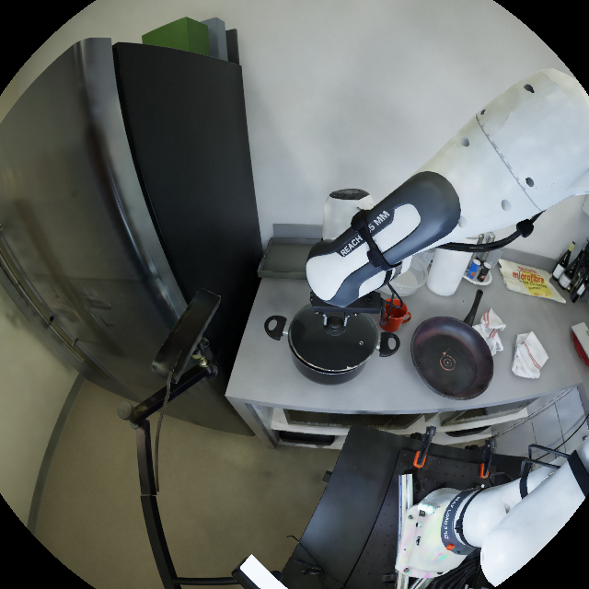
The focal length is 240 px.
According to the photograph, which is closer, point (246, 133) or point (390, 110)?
point (390, 110)

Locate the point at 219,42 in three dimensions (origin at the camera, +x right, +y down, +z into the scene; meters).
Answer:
(-0.252, -0.845, 0.480)

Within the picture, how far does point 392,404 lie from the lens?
603mm

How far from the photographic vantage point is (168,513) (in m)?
0.93

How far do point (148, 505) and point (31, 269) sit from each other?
32.21 inches

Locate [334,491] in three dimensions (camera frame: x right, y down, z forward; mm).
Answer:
(89, 440, 417)

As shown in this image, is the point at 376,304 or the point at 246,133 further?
the point at 246,133

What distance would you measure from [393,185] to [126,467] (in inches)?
90.37

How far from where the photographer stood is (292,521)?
0.95 meters

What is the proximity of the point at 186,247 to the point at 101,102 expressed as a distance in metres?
0.39

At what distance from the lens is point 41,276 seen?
491mm

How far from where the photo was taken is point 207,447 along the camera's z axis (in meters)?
1.28

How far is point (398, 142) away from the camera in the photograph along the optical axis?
782mm

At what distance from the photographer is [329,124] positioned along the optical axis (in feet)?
2.57

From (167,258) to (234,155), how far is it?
491mm

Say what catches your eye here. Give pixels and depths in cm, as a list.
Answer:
- yellow printed cloth (531, 277): 91.4 cm
- dark frying pan (436, 346): 71.6 cm

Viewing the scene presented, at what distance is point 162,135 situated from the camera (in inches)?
14.80

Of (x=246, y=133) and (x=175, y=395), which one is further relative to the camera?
(x=246, y=133)
